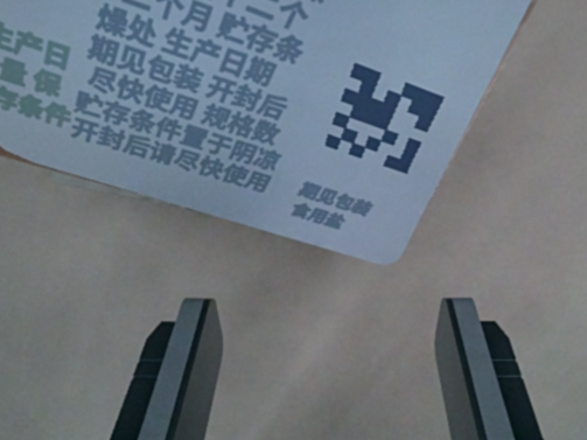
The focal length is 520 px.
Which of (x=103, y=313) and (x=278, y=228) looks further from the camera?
(x=103, y=313)

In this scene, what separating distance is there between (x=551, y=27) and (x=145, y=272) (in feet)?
0.520

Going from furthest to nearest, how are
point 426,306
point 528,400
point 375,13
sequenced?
point 426,306, point 528,400, point 375,13

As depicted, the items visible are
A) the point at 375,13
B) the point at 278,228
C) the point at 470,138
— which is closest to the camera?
the point at 375,13

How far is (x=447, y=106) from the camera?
63 mm

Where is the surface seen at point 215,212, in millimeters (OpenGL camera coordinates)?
(-11, 1, -76)

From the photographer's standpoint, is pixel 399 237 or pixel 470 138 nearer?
pixel 399 237

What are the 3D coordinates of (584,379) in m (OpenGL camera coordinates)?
(0.134, -0.073, -0.235)

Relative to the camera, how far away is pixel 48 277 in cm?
20.5

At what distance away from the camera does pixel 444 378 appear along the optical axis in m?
0.126

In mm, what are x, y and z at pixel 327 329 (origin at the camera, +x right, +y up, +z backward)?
(14, -45, -219)

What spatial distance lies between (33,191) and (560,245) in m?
0.183

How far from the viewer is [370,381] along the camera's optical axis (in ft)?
0.793

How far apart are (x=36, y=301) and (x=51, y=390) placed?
0.204 feet

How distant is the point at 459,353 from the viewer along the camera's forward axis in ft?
0.365

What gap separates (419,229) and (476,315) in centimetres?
6.6

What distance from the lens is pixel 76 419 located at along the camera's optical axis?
0.889ft

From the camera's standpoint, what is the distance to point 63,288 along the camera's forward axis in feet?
0.687

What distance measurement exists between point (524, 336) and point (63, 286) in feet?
0.611

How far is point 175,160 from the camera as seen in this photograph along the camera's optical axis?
7.1cm

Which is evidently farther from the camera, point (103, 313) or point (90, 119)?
point (103, 313)

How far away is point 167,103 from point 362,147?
2.5cm

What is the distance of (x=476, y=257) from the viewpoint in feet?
0.619
